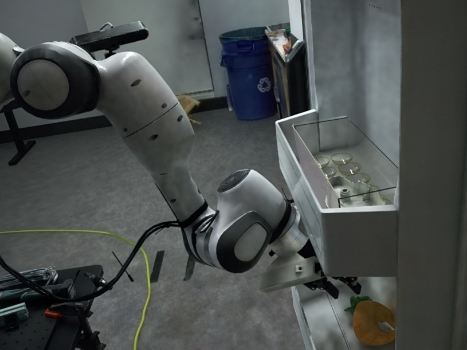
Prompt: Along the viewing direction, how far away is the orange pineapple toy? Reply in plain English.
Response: Its depth is about 0.962 metres.

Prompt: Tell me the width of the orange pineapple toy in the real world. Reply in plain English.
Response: About 0.077 metres across.

